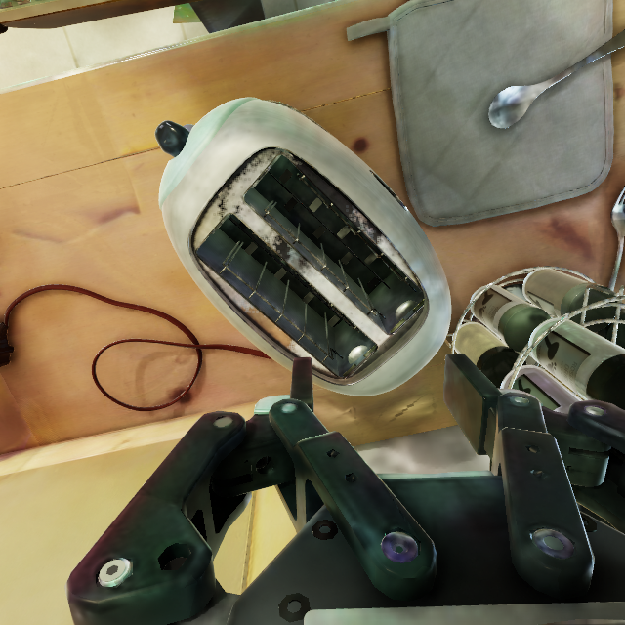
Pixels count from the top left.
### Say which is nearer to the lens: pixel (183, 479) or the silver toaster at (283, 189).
Pixel (183, 479), I think.

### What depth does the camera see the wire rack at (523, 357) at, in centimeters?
It's 31.7 cm away.

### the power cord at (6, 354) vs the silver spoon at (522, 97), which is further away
The power cord lies farther out.

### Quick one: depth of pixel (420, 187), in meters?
It's 0.434 m away.

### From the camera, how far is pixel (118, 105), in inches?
The depth is 16.2 in.

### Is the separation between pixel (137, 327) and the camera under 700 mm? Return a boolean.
true

